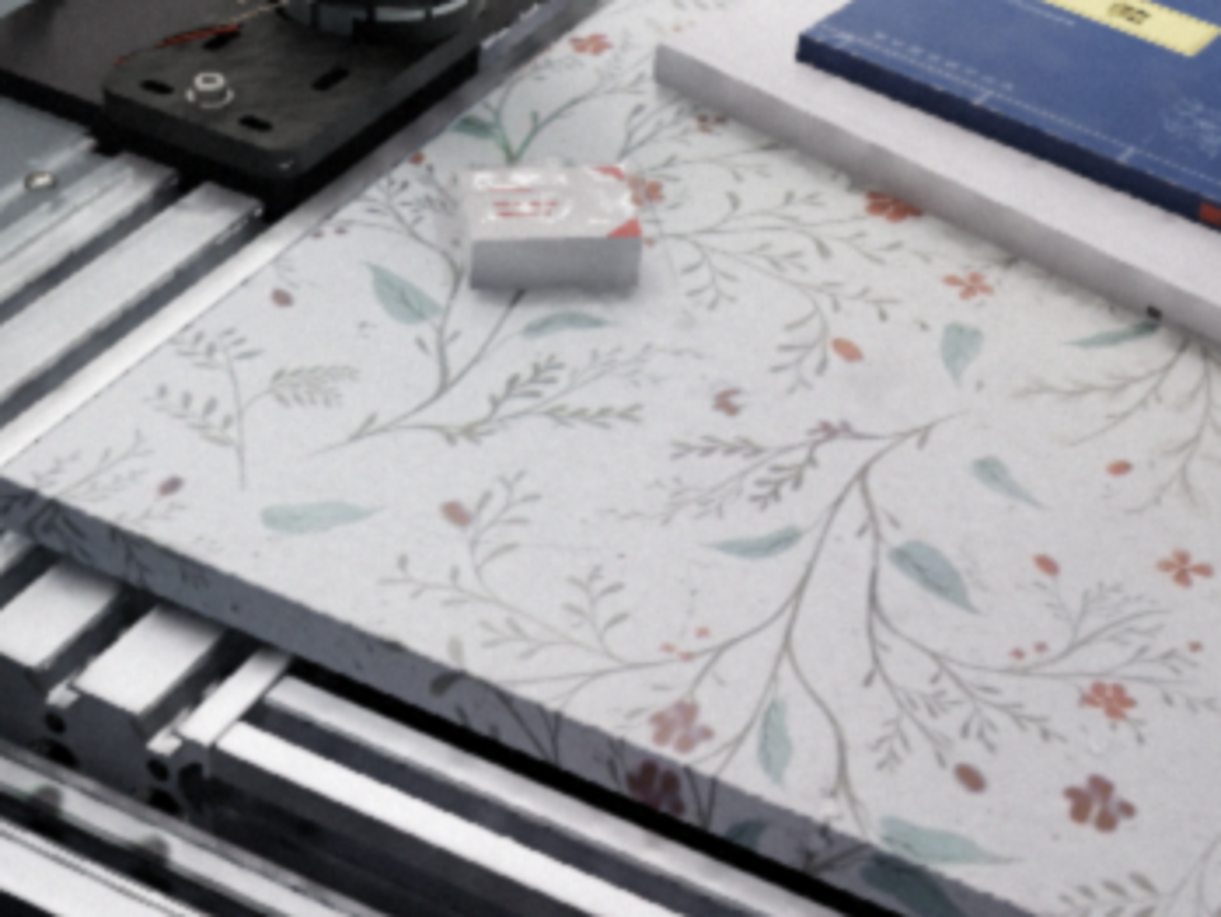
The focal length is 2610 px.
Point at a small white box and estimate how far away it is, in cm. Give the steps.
Location: (535, 256)
Endpoints: (436, 232), (659, 224)
Size in the image = √((659 − 436)² + (232 − 224)²) = 223 px
True size ≈ 6.4 cm
Depth = focal length × true size ÷ size in the image = 2610 × 6.4 ÷ 223 = 74.9 cm
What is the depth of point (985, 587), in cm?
64.8
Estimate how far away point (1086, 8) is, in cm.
86.8
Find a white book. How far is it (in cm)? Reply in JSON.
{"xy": [1132, 259], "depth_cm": 75.7}
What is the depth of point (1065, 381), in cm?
72.8
